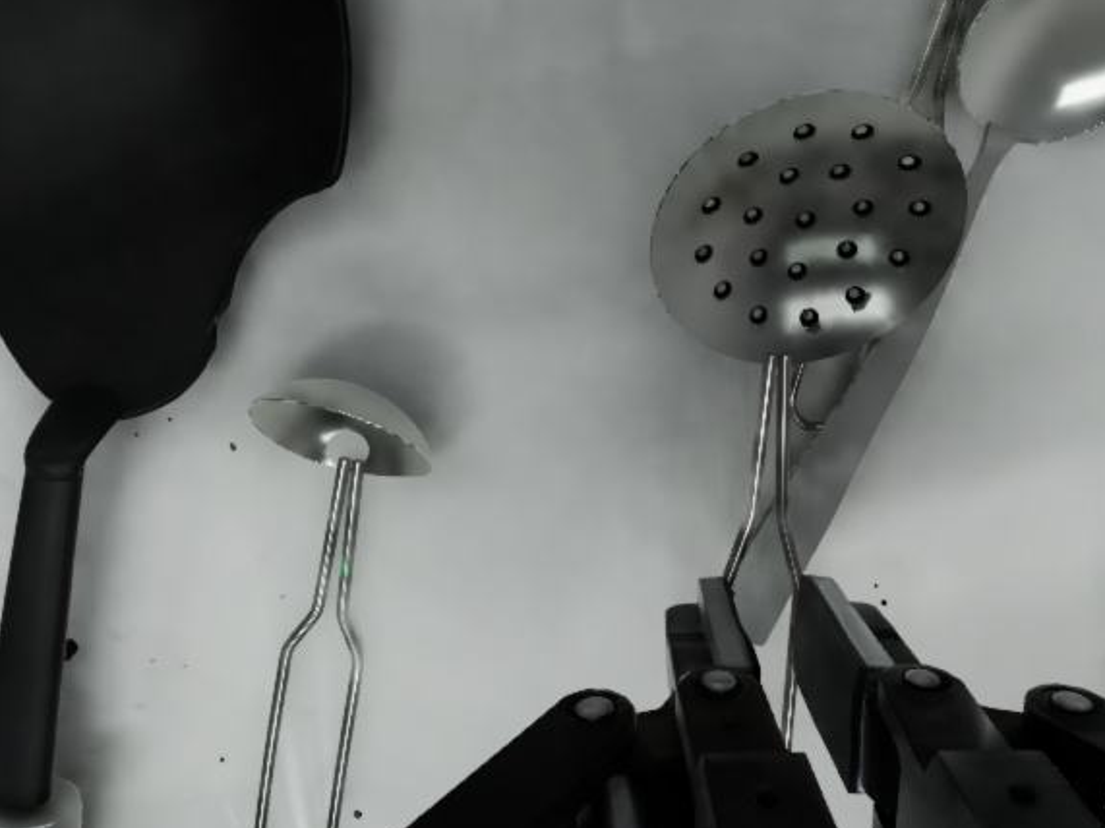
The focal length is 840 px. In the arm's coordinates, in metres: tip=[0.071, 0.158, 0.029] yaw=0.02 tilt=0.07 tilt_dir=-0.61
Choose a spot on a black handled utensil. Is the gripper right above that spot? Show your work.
Black handled utensil: at (91, 233)
Spot straight below the gripper: (725, 554)
Offset right in the image ≈ -0.130 m
Offset up in the image ≈ 0.075 m
Image right, in the arm's axes = (cos(yaw), sin(yaw)) = (cos(0.02), sin(0.02)) = (1.000, 0.020)
Image up, in the arm's axes = (-sin(yaw), cos(yaw)) = (-0.020, 1.000)
Move = offset right × image right + offset up × image up = -0.130 × (1.000, 0.020) + 0.075 × (-0.020, 1.000) = (-0.132, 0.072) m
Goal = tip + move = (0.071, 0.158) + (-0.132, 0.072) = (-0.061, 0.230) m
Distance to move = √((-0.132)² + 0.072²) = 0.150 m
Lined up (within 0.02 m)? 0.150 ≥ 0.02, so no
